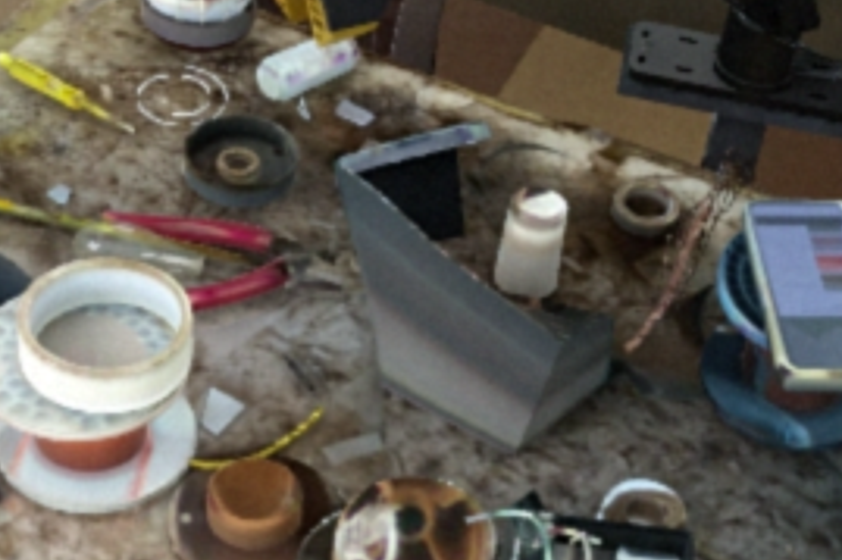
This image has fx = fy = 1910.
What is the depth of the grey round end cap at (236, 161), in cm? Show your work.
Actual span: about 8.5 cm
Edge pixels: (181, 161), (297, 161)
Apparent span = 297 - 181 = 116 px
Distance from the camera = focal length * actual span / apparent span = 1910 * 8.5 / 116 = 140.0 cm
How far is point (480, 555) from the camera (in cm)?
111.0
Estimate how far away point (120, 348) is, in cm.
113.4
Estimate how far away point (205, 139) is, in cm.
138.0
